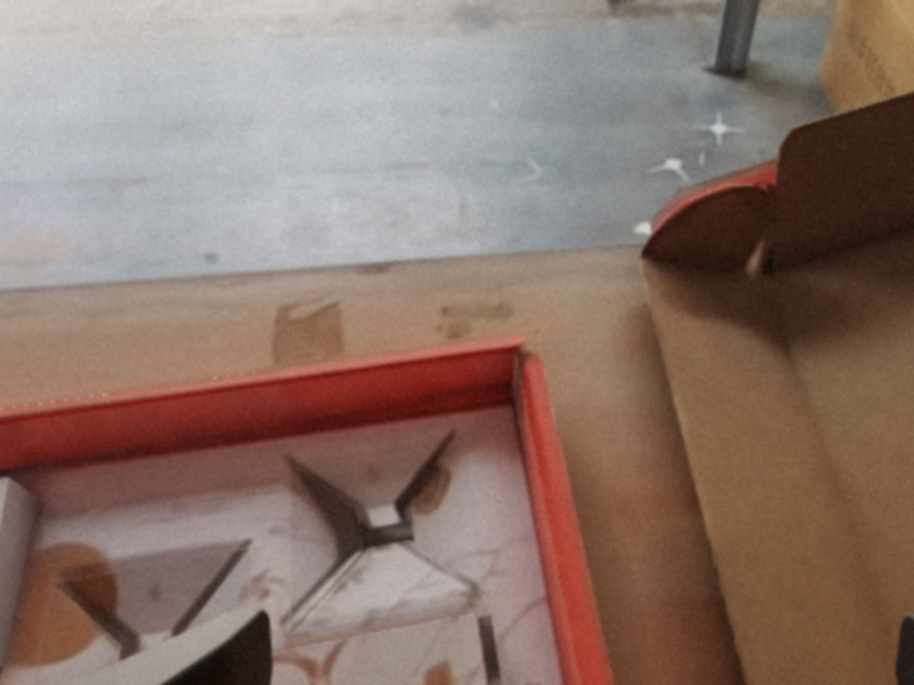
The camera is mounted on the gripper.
In the wrist camera image, what side-to-side and up-down translation aligns the tool tip with the spot at (467, 292)?
1. right by 0.05 meters / up by 0.02 meters
2. left by 0.05 meters / up by 0.02 meters
Answer: 2
Estimate the distance from the camera to the spot at (538, 292).
1. 0.94 meters
2. 0.50 meters
3. 1.74 meters
Answer: 2
How far does the spot at (363, 434) sit to either side of the jaws?
1. left by 0.09 meters
2. right by 0.09 meters
Answer: 1
Going by the picture from the wrist, should the gripper shift up or shift down to point at the spot at (538, 292)?
1. up
2. down
Answer: 1
How far does the hand need to go straight ahead to be even with the spot at (363, 434)?
1. 0.60 meters
2. 0.29 meters
3. 0.42 meters
4. 0.87 meters
Answer: 2
